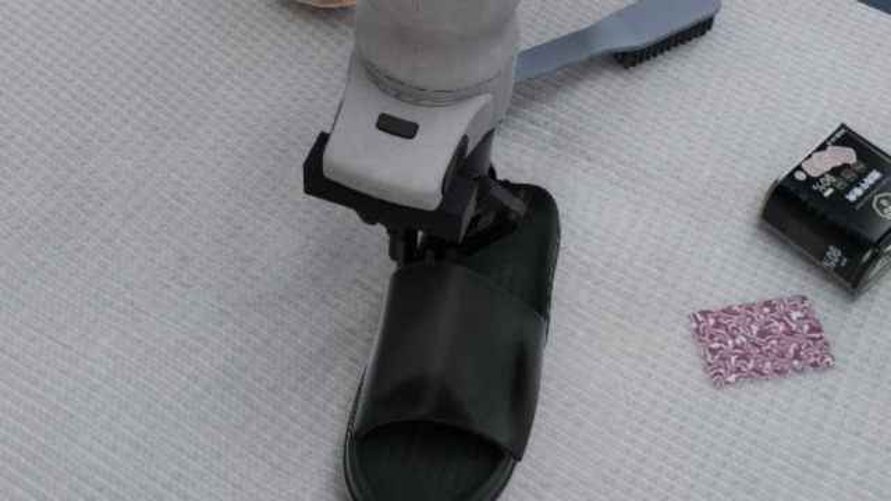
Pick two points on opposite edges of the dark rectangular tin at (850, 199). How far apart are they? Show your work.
True size ≈ 9.4 cm
Edges: (808, 254), (887, 153)
Apparent size = √((887 - 808)² + (254 - 153)²) = 128 px
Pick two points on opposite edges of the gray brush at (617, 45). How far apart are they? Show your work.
True size ≈ 4.4 cm
Edges: (605, 16), (627, 69)
Apparent size = √((627 - 605)² + (69 - 16)²) = 57 px
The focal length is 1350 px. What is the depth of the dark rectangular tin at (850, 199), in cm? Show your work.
Depth = focal length · true size / apparent size = 1350 · 9.4 / 128 = 99.1 cm
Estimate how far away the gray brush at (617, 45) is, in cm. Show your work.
Depth = focal length · true size / apparent size = 1350 · 4.4 / 57 = 104.2 cm
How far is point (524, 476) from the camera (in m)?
0.851
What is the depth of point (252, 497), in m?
0.832
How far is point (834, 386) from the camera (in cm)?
90.3
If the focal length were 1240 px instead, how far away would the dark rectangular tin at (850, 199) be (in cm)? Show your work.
Depth = focal length · true size / apparent size = 1240 · 9.4 / 128 = 91.1 cm
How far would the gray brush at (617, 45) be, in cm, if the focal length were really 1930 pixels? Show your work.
Depth = focal length · true size / apparent size = 1930 · 4.4 / 57 = 149.0 cm
